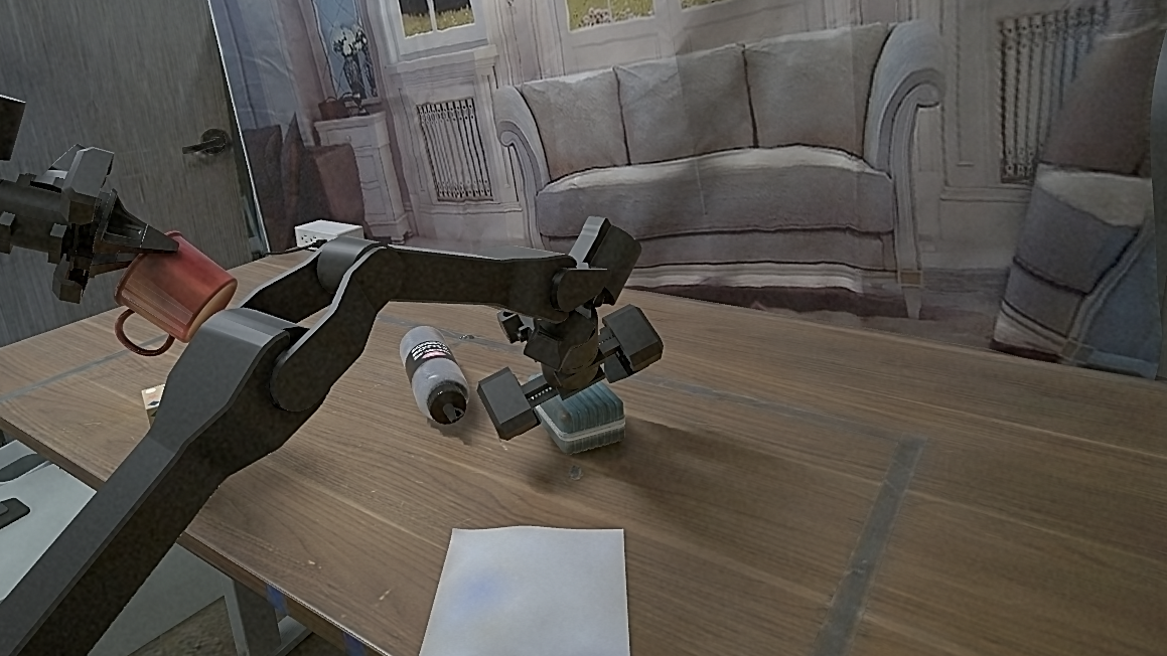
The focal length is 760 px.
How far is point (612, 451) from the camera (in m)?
0.798
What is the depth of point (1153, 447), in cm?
73.2
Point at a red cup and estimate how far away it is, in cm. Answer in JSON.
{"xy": [150, 282], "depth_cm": 73.3}
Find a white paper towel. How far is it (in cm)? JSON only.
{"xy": [555, 616], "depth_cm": 58.4}
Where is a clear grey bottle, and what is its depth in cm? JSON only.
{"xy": [425, 352], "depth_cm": 92.4}
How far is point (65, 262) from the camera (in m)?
0.752
